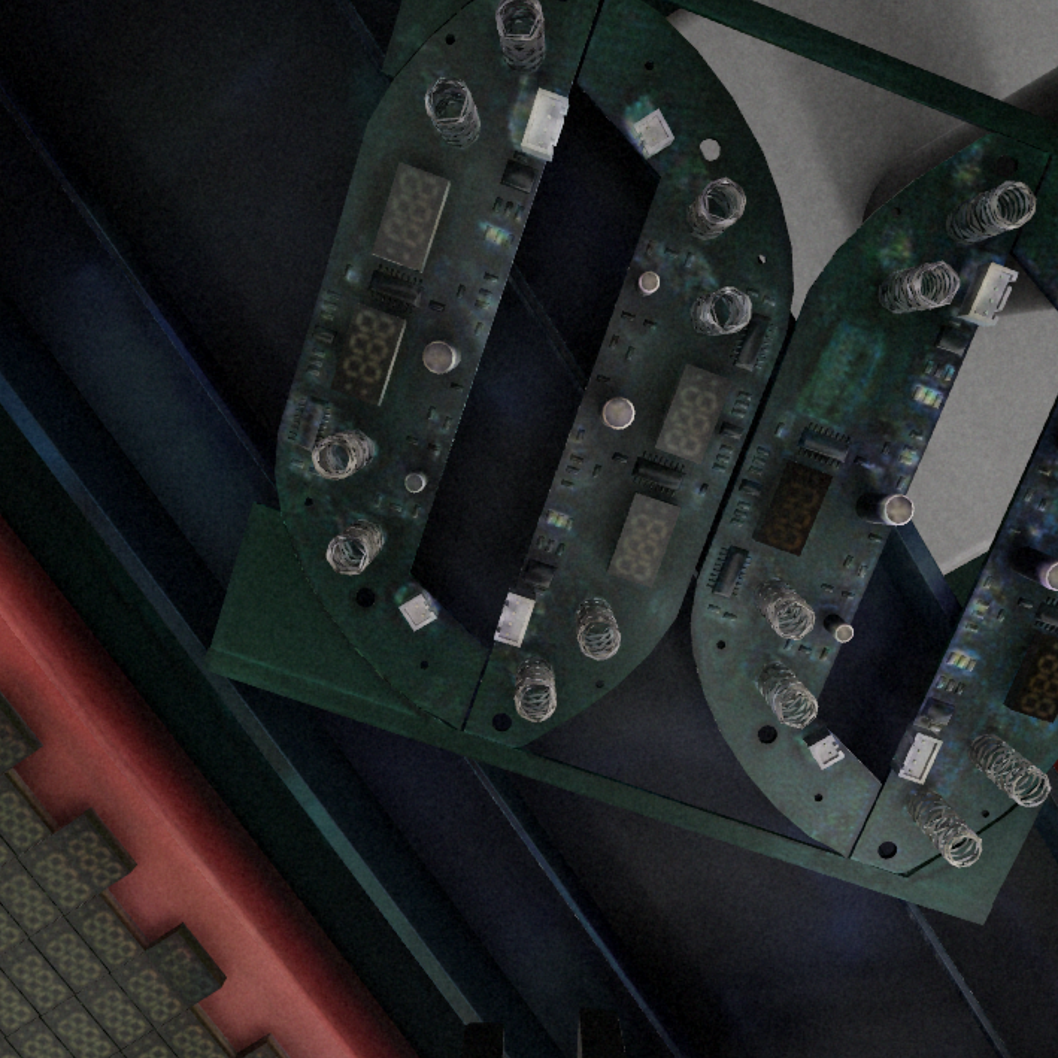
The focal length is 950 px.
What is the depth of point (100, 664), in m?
0.246
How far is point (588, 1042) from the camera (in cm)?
17.1
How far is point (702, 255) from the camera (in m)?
0.198
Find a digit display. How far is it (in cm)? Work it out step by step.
Pixel: (370, 346)
Opposite edges: (355, 396), (381, 311)
Apparent span = sqrt((381 - 355)^2 + (396 - 311)^2) = 89 px
Physical span ≈ 1.8 cm
Depth = focal length * physical span / apparent span = 950 * 1.8 / 89 = 19.2 cm
